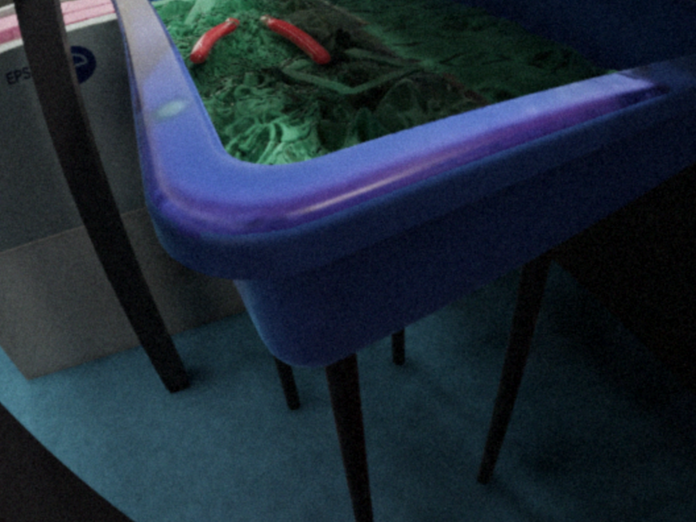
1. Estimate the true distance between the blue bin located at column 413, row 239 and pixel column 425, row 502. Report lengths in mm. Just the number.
670
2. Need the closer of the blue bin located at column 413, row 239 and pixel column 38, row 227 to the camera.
blue bin located at column 413, row 239
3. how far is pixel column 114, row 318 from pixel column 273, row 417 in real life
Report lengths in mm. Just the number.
336
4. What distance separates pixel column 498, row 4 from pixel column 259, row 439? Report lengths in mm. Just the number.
691
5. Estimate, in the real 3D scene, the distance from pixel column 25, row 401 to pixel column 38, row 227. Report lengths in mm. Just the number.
378
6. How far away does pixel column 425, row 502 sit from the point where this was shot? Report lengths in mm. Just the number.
659
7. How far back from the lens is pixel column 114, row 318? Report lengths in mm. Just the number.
812
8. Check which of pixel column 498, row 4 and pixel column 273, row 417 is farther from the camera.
pixel column 273, row 417
